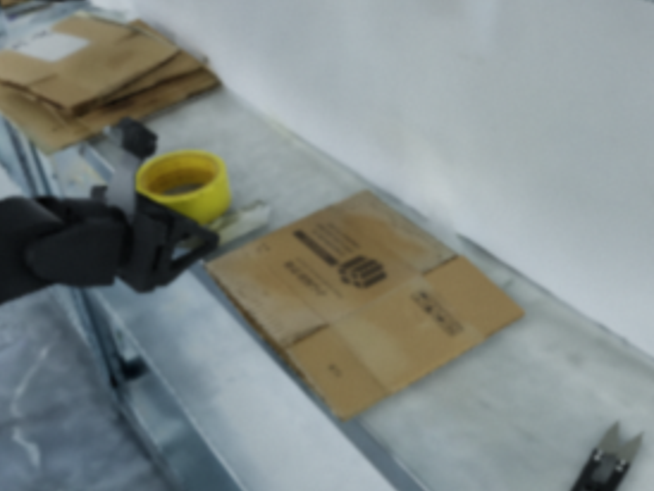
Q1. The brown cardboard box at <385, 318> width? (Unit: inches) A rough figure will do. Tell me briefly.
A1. I'd say 7 in.

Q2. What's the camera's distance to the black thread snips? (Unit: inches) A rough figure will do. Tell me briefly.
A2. It's 22 in away.

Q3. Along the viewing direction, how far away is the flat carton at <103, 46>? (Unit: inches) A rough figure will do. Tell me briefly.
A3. Depth: 42 in.

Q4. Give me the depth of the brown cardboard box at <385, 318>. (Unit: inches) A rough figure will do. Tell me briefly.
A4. I'd estimate 26 in.

